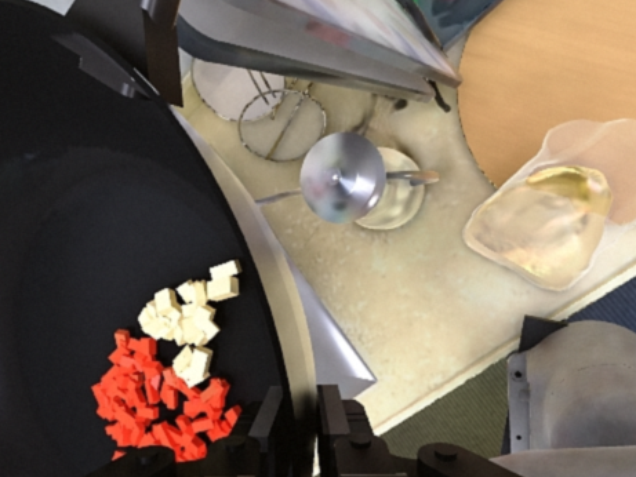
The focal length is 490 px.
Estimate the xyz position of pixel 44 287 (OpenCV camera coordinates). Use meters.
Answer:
(-0.151, 0.027, 0.263)

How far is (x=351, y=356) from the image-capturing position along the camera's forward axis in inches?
27.20

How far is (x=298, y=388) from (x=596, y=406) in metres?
0.339

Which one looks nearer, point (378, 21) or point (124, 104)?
point (124, 104)

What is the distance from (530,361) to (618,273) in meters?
0.146

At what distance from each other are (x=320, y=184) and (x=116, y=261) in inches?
11.42

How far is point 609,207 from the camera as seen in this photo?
21.06 inches

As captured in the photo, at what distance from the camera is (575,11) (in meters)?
0.569

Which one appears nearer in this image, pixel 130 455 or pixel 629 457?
pixel 130 455

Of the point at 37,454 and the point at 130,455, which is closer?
the point at 130,455

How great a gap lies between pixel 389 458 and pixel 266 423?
34mm

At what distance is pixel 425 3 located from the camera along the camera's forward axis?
61.7cm

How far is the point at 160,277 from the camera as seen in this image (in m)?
0.226

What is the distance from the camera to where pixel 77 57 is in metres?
0.166

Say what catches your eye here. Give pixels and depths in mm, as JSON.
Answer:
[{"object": "shiny domed lid", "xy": [330, 174], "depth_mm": 479}, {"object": "chopped red chili", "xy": [211, 399], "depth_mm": 206}, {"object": "wire skimmer", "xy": [305, 116], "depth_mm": 705}, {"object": "chopped garlic", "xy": [196, 323], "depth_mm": 200}]

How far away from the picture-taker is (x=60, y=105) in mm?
213

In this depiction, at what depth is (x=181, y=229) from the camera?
22.0cm

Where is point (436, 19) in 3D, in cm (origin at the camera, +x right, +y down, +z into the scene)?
(14.5, -26.7, 61.2)
